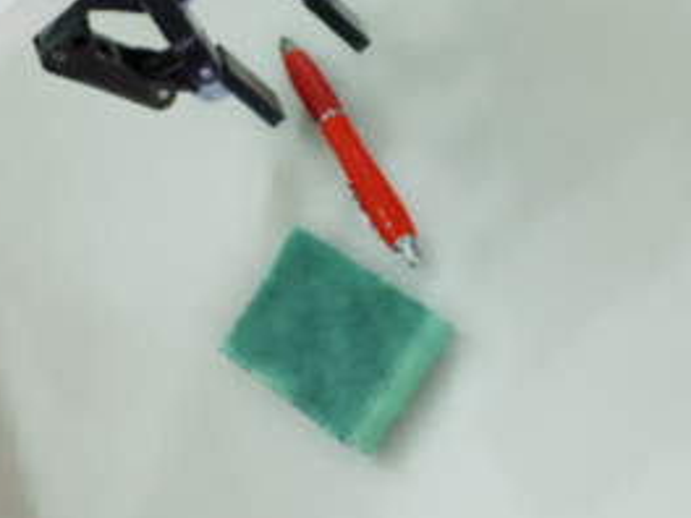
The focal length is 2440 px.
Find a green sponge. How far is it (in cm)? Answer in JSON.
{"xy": [354, 328], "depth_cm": 94.7}
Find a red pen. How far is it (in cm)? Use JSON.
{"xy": [388, 207], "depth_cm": 96.8}
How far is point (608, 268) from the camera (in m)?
0.92
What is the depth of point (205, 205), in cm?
104.0
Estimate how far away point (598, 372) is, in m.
0.90
